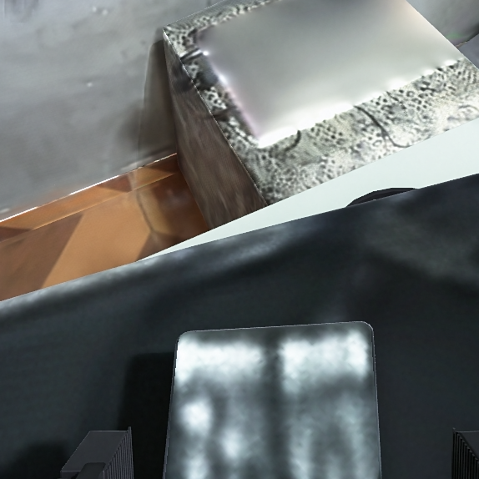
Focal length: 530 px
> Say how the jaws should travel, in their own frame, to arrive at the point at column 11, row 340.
left by 92 millimeters, up by 8 millimeters, forward by 58 millimeters
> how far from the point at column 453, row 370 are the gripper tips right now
74 millimeters
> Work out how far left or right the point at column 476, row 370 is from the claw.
right by 62 millimeters
